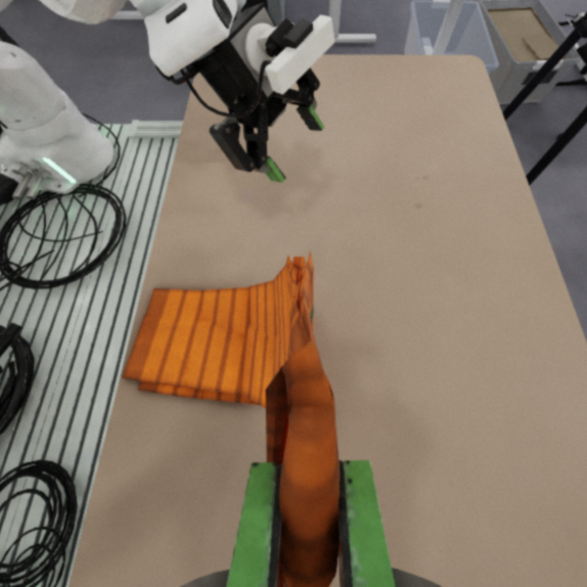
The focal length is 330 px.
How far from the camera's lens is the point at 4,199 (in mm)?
652

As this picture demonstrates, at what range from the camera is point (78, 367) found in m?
0.595

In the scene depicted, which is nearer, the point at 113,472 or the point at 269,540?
the point at 269,540

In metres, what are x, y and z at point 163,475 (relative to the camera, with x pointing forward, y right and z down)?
(0.432, -0.138, 0.180)

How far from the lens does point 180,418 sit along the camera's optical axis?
17.50 inches

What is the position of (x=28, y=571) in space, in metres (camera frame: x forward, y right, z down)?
(0.540, -0.333, 0.327)

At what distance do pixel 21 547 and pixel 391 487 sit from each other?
1.607ft

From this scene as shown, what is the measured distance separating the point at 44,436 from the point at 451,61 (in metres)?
0.974

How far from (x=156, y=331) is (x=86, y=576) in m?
0.236

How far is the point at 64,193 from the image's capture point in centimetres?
67.2

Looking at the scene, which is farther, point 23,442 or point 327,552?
point 23,442

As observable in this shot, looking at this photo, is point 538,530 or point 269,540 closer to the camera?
point 269,540

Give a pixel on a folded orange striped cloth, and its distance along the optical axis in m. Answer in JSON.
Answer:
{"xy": [185, 340], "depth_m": 0.456}

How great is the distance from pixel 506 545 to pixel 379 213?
404 mm

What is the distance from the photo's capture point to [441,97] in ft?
1.818

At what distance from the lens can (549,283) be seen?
45.7 centimetres

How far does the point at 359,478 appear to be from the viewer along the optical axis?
0.087 metres

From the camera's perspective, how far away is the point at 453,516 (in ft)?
1.329
